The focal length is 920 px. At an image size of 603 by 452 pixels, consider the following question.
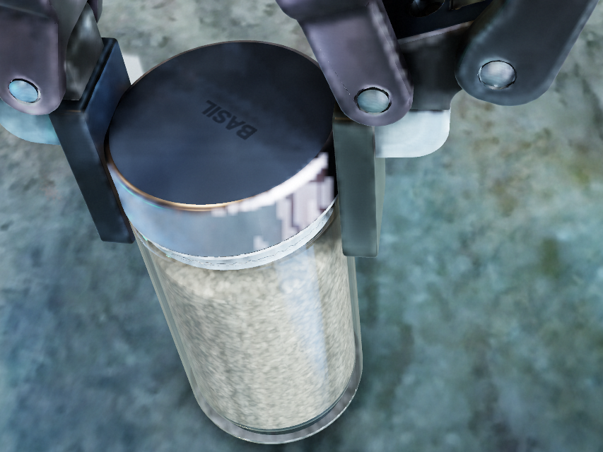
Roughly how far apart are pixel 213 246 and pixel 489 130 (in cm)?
15.7

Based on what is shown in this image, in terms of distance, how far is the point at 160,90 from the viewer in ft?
0.565

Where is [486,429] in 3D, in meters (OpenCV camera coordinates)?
(0.046, 0.051, 0.229)

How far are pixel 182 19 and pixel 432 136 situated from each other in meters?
0.215

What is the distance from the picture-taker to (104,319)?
26.3cm

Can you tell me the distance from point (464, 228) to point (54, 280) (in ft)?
0.403

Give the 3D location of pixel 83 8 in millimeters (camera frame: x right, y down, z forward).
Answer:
(-36, -36, 152)

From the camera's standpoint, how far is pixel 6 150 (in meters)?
0.312

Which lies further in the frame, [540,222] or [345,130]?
[540,222]

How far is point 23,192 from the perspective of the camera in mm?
298

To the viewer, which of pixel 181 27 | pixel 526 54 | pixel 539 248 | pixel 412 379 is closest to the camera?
pixel 526 54

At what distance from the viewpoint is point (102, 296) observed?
268mm

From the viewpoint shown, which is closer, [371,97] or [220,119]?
[371,97]

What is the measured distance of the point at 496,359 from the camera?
9.50 inches

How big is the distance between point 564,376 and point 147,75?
133mm

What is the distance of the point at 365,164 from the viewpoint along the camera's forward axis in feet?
0.511

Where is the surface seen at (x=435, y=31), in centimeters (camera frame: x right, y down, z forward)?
(2.0, -2.9, 13.7)

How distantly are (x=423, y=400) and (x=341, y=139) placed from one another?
0.105 metres

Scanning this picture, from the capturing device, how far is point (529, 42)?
5.05 inches

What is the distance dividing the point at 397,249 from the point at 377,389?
0.151ft

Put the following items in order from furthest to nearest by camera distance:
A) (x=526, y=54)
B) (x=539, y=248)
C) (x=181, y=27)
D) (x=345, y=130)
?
1. (x=181, y=27)
2. (x=539, y=248)
3. (x=345, y=130)
4. (x=526, y=54)

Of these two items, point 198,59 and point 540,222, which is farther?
point 540,222

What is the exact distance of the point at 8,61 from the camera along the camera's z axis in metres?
0.146
